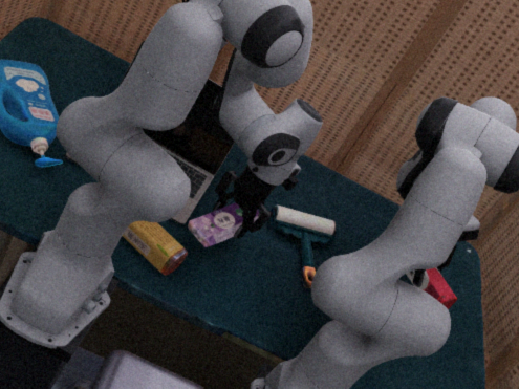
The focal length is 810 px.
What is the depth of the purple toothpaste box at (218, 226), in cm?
185.5
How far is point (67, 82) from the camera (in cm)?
198.2
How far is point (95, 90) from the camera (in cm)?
201.2
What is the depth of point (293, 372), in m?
1.50
